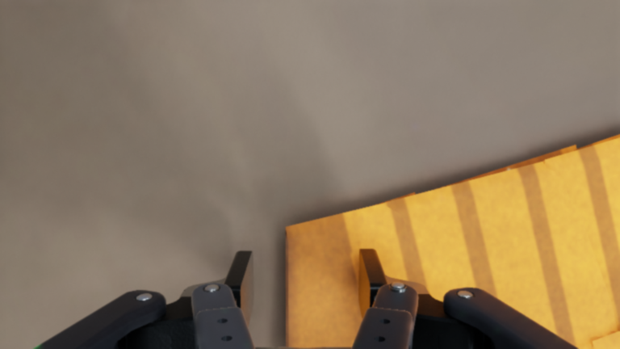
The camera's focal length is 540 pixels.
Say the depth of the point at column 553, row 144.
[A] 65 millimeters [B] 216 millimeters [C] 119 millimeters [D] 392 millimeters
[B]
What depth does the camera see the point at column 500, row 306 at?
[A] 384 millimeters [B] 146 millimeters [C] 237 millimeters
[B]
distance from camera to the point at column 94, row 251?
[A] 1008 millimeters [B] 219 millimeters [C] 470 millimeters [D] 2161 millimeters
[B]
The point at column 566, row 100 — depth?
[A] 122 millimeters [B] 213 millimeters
[B]
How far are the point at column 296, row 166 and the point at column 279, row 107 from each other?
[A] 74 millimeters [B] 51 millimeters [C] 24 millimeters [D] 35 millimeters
[C]
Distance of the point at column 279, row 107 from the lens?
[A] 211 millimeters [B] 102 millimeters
[A]
